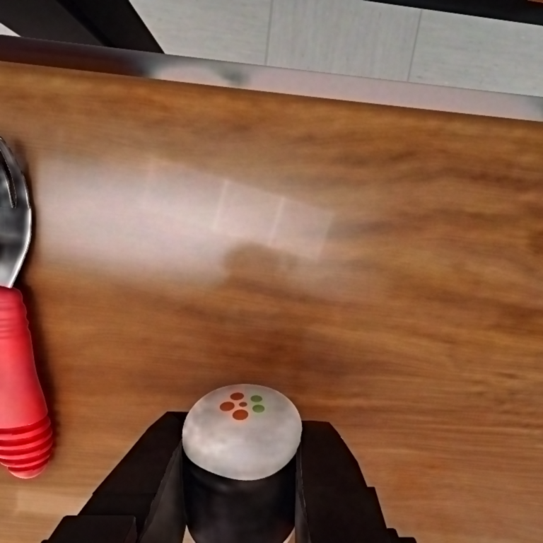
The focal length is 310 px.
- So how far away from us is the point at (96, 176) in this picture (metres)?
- The depth is 0.109 metres.
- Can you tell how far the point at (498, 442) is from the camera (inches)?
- I'd estimate 5.4 inches.
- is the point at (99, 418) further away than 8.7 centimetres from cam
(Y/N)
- Y
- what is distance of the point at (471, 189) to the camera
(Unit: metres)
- Roughly 0.113 metres from the viewpoint.
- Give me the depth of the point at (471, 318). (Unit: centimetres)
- Close to 12.4 centimetres.
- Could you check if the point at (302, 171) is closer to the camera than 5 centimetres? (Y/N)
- N
